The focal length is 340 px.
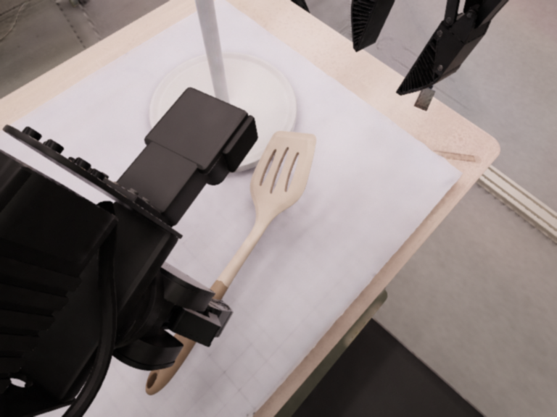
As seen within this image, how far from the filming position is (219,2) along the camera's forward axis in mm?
594

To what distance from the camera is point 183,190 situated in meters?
0.174

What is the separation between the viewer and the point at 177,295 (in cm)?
19.3

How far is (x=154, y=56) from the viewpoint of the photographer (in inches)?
21.16

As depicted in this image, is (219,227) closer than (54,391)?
No

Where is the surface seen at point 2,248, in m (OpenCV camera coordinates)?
(-0.080, 0.012, 0.098)

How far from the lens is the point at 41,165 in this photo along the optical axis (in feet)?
1.494

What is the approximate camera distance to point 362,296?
0.413 meters

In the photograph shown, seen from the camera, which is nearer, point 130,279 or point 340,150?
point 130,279

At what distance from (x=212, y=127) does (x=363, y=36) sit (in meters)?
0.196

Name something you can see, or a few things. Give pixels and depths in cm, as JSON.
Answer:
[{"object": "slotted spatula", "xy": [265, 212], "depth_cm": 38.5}]

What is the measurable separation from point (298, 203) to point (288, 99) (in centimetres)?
16.1

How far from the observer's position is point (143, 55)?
1.763 feet

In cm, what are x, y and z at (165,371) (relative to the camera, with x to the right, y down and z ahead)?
(-10.4, 15.1, 31.3)

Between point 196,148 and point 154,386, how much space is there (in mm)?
243

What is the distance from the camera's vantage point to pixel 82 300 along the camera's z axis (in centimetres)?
16.8

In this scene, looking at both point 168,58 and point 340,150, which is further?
point 168,58

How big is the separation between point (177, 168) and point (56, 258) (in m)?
0.077
